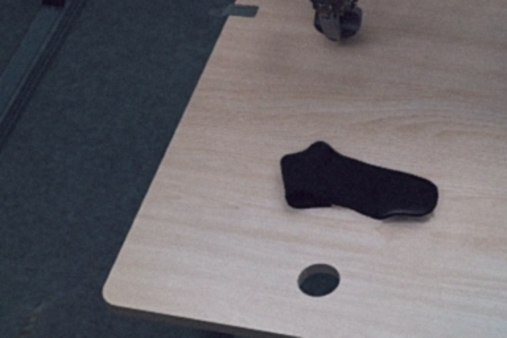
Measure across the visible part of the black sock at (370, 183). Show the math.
True size ≈ 19.1 cm
Edges: (281, 171), (438, 193)
Size in pixels = √((438 - 281)² + (193 - 171)²) = 159 px
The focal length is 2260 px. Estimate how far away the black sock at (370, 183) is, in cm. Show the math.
Distance = focal length × true size / size in pixels = 2260 × 19.1 / 159 = 271.5 cm
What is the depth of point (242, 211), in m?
2.711
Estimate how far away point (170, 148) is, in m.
2.803
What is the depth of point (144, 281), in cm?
265.7
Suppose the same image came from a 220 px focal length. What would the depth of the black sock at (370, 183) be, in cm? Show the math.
Distance = focal length × true size / size in pixels = 220 × 19.1 / 159 = 26.4 cm
